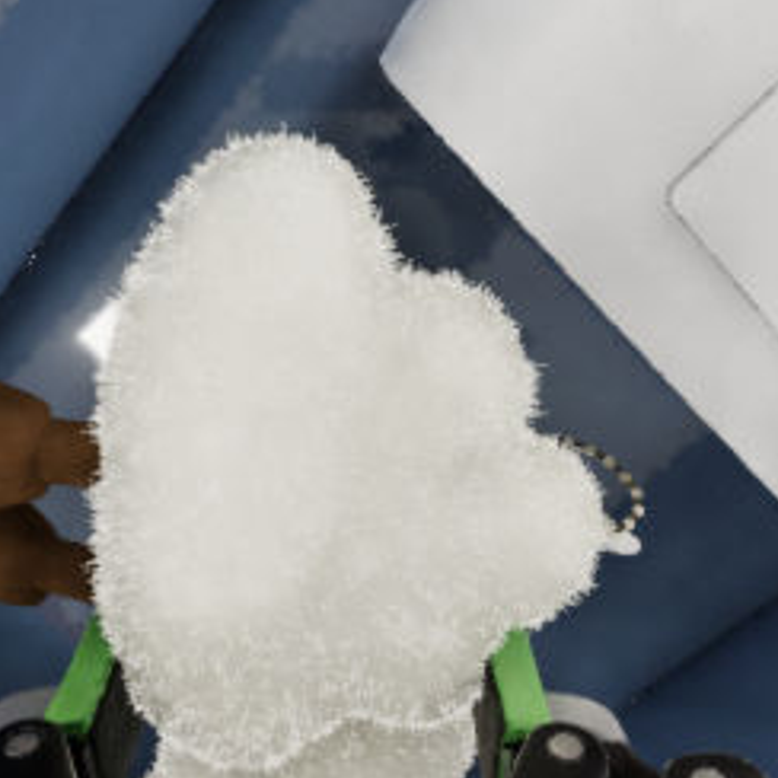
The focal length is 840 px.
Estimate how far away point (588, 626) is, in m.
0.216
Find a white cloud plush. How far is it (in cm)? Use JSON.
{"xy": [250, 559], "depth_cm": 11.9}
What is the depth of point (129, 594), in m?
0.130
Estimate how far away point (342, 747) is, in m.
0.187
